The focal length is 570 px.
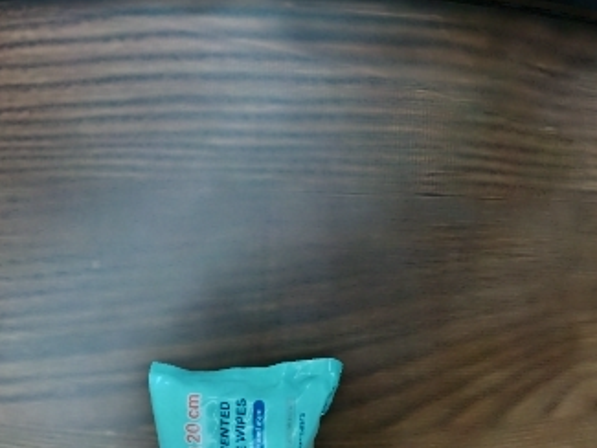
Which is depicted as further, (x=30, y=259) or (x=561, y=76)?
(x=561, y=76)

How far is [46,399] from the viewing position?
24.6 centimetres

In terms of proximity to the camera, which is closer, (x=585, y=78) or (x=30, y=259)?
(x=30, y=259)

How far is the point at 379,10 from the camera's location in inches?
9.73

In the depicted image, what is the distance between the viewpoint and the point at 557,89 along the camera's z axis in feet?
0.857

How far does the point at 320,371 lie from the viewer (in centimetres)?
24.6

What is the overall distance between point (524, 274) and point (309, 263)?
108 millimetres

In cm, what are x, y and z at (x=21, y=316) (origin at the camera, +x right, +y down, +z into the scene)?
(-12.8, 4.3, 24.1)

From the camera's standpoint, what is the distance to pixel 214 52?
24.1 centimetres

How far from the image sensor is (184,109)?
24.1 centimetres

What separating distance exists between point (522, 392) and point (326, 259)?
12.8 centimetres

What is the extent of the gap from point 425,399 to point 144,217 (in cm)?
15.9

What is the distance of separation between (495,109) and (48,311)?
0.229 metres

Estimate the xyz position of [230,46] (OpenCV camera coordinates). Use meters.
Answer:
(-0.029, -0.078, 0.241)

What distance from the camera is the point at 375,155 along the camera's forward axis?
253 millimetres

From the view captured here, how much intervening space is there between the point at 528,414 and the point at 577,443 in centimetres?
4.4

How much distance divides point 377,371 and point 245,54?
0.157 metres

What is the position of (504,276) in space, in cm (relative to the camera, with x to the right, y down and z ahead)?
(10.1, 2.5, 26.7)

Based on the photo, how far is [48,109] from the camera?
0.767 feet

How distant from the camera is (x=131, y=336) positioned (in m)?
0.248
